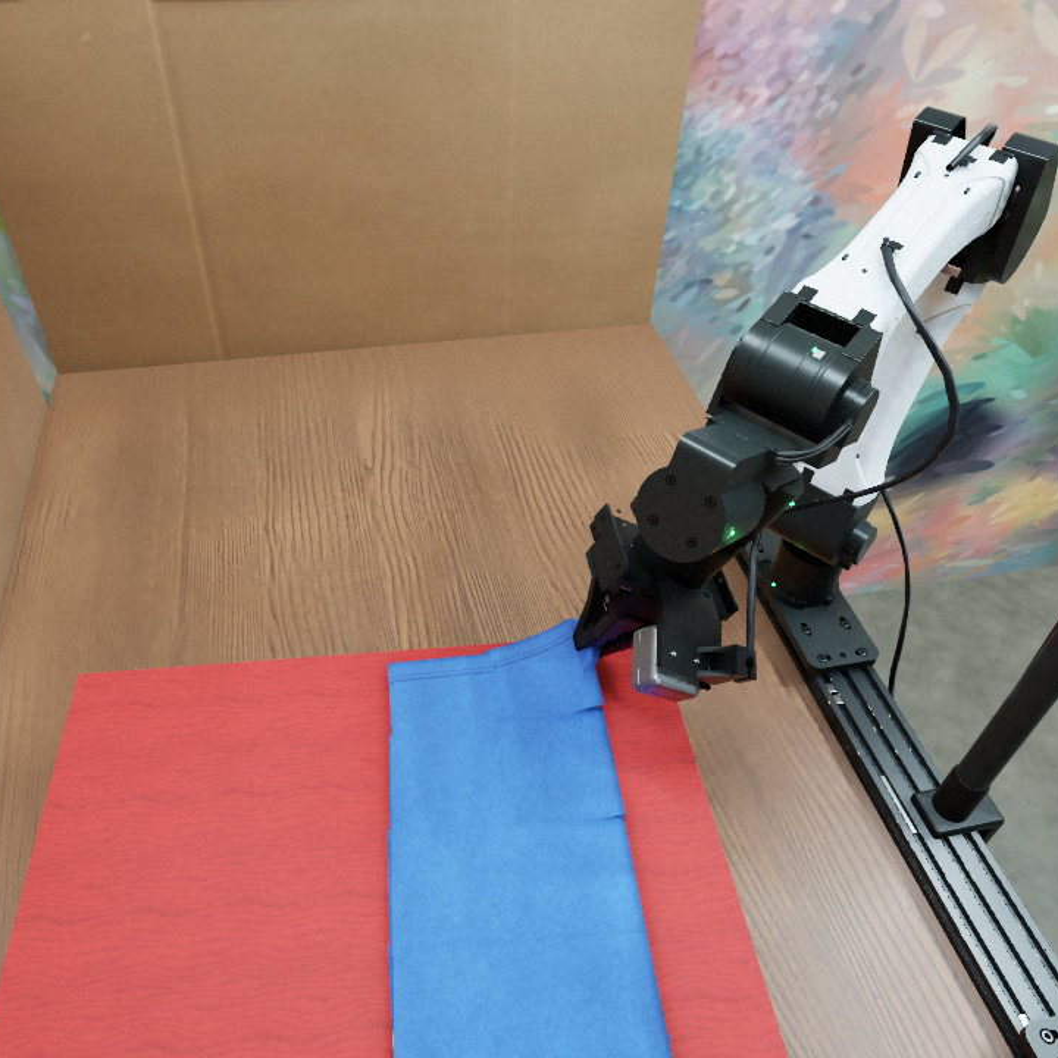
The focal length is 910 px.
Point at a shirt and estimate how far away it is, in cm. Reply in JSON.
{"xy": [520, 857], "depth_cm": 60.1}
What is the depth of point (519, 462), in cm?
107.1
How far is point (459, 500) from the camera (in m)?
1.020
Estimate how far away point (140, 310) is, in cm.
113.5
